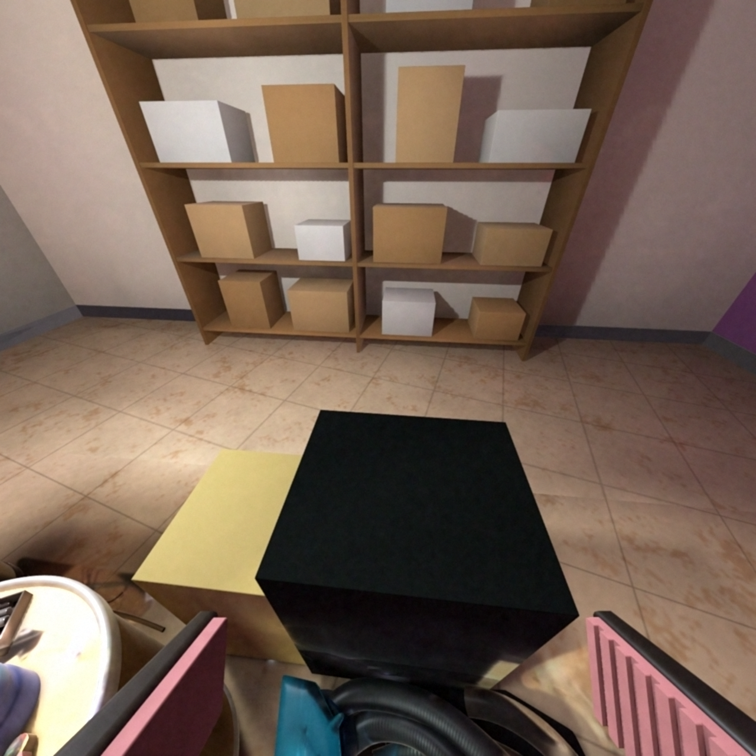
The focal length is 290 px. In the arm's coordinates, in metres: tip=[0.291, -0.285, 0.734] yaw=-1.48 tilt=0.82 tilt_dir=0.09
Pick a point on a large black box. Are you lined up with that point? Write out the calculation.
Large black box: at (434, 521)
Going straight down, the gripper lands: below the image
Error right in the image ≈ 0.087 m
Error up in the image ≈ 0.223 m
Image right, in the arm's axes = (cos(yaw), sin(yaw)) = (cos(-1.48), sin(-1.48)) = (0.091, -0.996)
Image up, in the arm's axes = (-sin(yaw), cos(yaw)) = (0.996, 0.091)
Move = error right × image right + error up × image up = 0.087 × (0.091, -0.996) + 0.223 × (0.996, 0.091) = (0.230, -0.066) m
Goal = tip + move = (0.291, -0.285) + (0.230, -0.066) = (0.521, -0.351) m
Distance to move = √(0.230² + (-0.066)²) = 0.239 m
Lined up (within 0.02 m)? 0.239 ≥ 0.02, so no
